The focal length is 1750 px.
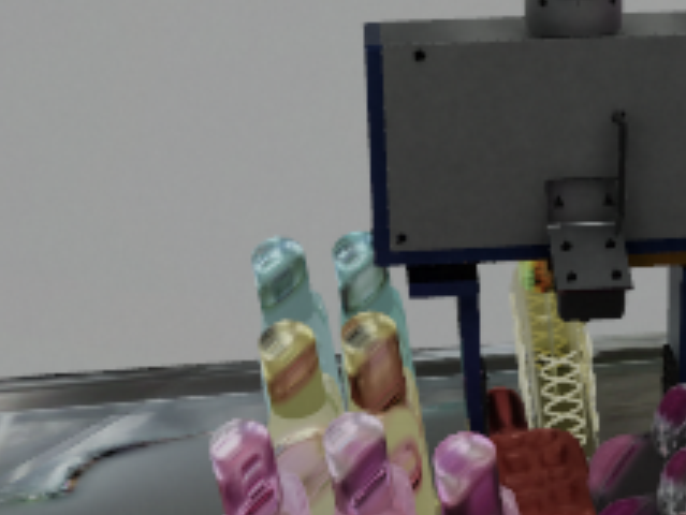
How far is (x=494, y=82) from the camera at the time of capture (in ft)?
2.043

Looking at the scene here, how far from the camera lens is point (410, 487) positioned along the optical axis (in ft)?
2.163

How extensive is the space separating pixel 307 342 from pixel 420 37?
0.410ft

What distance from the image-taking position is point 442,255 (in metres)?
0.644

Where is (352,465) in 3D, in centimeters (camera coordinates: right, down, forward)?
(0.4, 7.2, 61.5)

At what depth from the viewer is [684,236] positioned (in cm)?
64.2

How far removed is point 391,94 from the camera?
62.4 cm

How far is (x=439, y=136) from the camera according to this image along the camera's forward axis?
0.629 meters

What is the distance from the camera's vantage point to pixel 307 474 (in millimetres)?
674

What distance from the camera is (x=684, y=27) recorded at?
62.9 centimetres

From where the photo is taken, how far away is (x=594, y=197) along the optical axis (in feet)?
2.082

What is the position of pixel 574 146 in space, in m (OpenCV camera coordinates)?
(0.084, -0.040, 0.630)

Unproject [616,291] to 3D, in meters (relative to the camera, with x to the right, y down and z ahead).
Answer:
(0.096, 0.012, 0.614)
